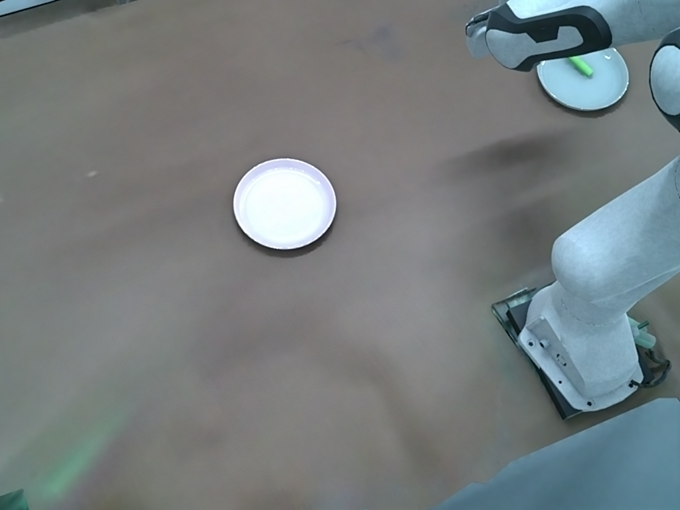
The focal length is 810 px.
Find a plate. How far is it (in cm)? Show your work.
Location: (270, 210)
Opposite edges: (233, 203), (335, 203)
Span in the image = 335 - 233 = 102 px
Physical span: about 18.5 cm
Distance from the camera = focal length * physical span / span in the image = 810 * 18.5 / 102 = 146.9 cm
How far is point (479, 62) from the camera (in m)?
1.639
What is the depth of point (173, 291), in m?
1.402
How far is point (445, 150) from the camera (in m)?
1.548
